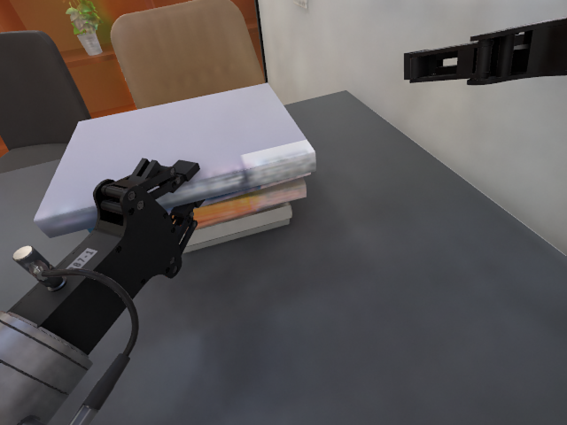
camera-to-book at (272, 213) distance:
35.0 centimetres
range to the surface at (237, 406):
25.2 centimetres
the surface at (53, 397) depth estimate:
14.8 centimetres
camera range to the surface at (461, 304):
29.7 centimetres
